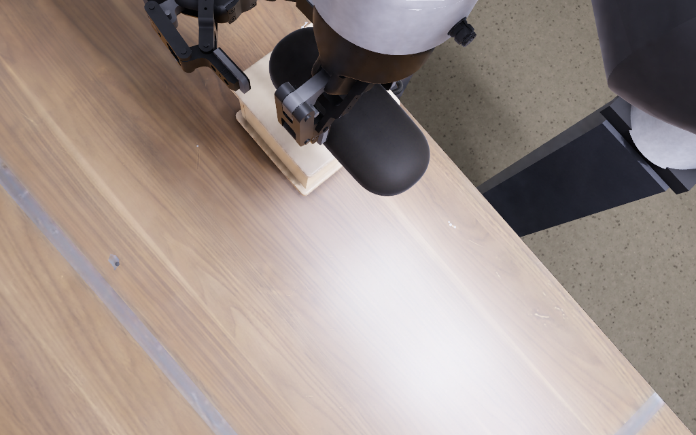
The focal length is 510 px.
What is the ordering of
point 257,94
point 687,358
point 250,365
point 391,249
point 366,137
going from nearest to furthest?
point 366,137, point 257,94, point 250,365, point 391,249, point 687,358

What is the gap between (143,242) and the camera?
665mm

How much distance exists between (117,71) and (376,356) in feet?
1.72

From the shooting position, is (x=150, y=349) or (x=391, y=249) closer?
(x=150, y=349)

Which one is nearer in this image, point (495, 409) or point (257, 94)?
point (257, 94)

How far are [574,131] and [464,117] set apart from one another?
2.563ft

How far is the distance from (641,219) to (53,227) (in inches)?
68.22

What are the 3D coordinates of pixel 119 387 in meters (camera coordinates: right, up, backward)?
(-0.281, -0.209, -0.630)

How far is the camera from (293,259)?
0.69m

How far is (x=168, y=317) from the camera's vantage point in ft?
2.14

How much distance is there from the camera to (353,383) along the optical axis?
0.67 m

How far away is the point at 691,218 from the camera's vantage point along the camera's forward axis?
1.75 m

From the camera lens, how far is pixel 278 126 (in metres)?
0.60

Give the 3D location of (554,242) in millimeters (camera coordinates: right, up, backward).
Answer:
(674, -83, -1668)

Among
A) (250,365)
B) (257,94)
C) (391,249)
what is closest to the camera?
(257,94)

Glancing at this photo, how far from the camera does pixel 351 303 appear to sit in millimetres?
685

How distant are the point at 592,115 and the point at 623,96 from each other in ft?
2.79

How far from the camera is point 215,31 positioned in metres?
0.43

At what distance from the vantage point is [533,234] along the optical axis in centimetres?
166.4

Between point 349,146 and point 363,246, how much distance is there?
1.017 ft

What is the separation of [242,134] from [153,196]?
0.476ft

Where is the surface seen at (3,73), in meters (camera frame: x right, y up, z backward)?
(-0.458, 0.191, -0.681)

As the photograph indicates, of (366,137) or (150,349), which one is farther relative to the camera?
(150,349)
